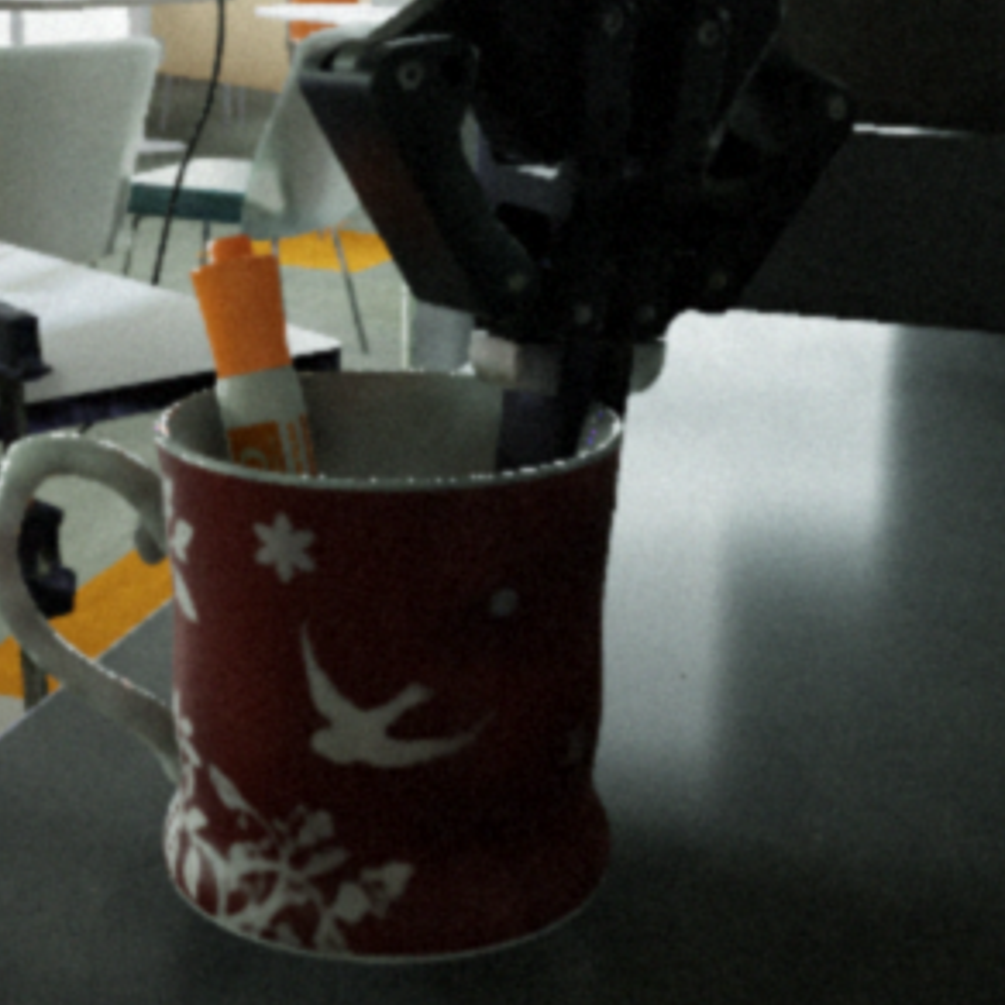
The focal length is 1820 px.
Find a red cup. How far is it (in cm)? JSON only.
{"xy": [349, 714], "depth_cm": 32.6}
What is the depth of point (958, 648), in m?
0.522
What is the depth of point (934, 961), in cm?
36.3
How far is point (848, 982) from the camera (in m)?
0.356
